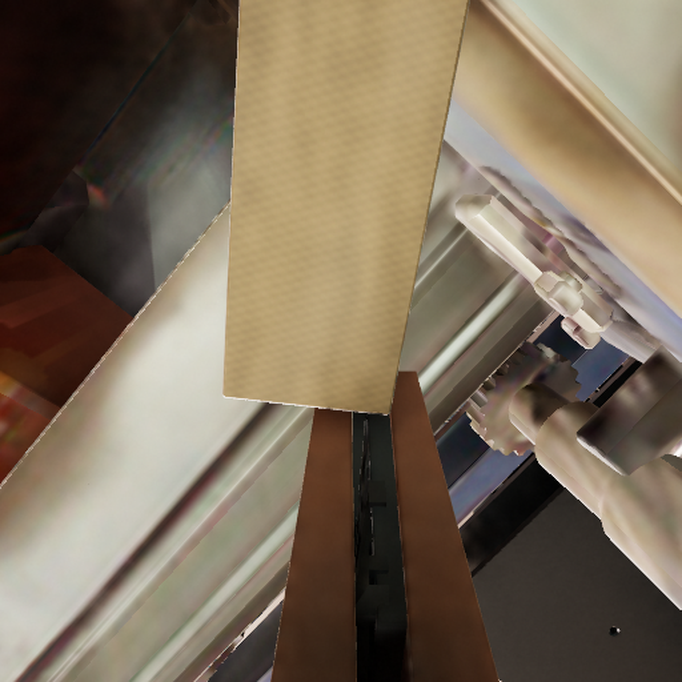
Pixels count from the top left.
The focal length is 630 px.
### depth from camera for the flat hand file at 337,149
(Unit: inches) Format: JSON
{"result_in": 2.7}

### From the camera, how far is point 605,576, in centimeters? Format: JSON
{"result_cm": 71.5}

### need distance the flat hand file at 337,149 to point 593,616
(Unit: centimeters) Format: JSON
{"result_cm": 79.8}

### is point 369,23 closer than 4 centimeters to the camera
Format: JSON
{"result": false}

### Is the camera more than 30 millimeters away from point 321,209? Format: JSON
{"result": true}

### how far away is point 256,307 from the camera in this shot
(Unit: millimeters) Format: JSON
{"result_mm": 74}

